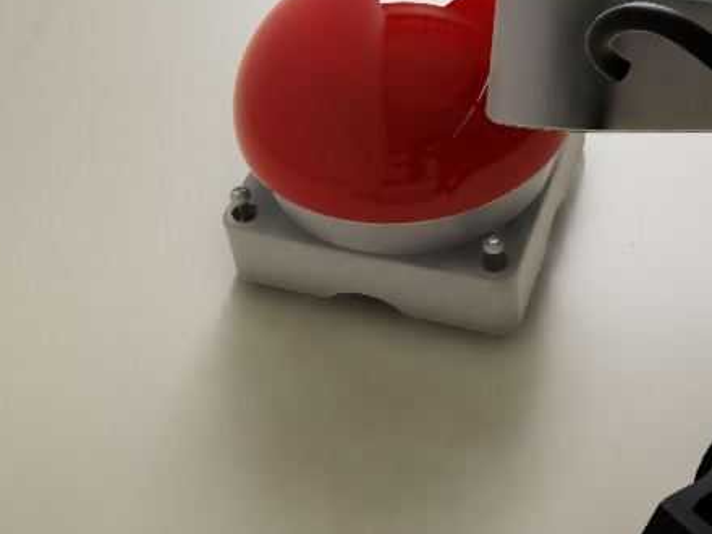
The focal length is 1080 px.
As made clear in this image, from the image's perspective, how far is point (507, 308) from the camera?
0.27 m

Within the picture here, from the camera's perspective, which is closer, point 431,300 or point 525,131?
point 525,131

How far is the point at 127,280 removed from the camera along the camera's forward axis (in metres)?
0.31

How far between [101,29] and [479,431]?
0.22m

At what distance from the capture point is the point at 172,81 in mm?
372

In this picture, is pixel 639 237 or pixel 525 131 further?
pixel 639 237

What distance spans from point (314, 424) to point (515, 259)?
2.55 inches

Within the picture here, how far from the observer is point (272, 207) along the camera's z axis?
0.957 feet

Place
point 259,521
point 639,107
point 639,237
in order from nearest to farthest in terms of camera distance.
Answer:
point 639,107 < point 259,521 < point 639,237

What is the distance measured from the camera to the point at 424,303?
0.922 ft

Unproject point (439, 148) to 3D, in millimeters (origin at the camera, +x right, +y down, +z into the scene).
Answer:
(19, -27, 249)

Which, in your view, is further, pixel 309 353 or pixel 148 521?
pixel 309 353

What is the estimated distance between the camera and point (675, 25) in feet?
0.40

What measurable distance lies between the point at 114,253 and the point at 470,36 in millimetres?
128

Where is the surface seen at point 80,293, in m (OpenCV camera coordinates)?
(-0.078, 0.008, 0.310)

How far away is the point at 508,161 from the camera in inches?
10.04

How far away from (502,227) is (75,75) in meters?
0.18

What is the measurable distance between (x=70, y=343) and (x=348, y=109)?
0.350 feet

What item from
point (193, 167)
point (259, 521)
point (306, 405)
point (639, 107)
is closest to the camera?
point (639, 107)

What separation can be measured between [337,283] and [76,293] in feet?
0.25

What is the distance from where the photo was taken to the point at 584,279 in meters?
0.29

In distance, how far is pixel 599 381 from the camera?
26.7 centimetres

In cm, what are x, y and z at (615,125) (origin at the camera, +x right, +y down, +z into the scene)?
(3.8, -2.1, 15.8)
